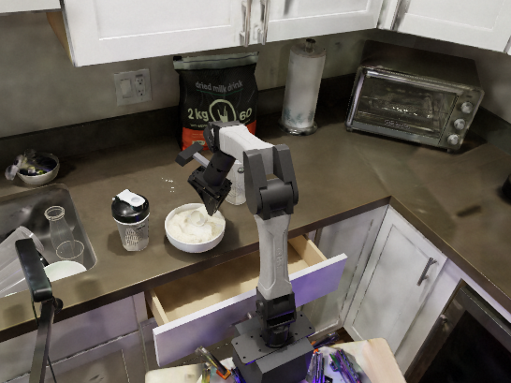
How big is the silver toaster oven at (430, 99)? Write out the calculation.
Real span ≈ 45.0 cm
Edges: (353, 83), (477, 110)
Apparent span = √((477 - 353)² + (110 - 83)²) = 127 px
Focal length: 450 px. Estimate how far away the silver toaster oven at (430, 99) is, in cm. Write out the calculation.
Depth = focal length × real span / apparent span = 450 × 45.0 / 127 = 159.4 cm
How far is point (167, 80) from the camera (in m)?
1.54
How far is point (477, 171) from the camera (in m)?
1.67
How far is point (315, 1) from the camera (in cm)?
126.6
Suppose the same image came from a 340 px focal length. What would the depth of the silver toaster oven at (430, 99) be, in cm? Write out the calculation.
Depth = focal length × real span / apparent span = 340 × 45.0 / 127 = 120.5 cm
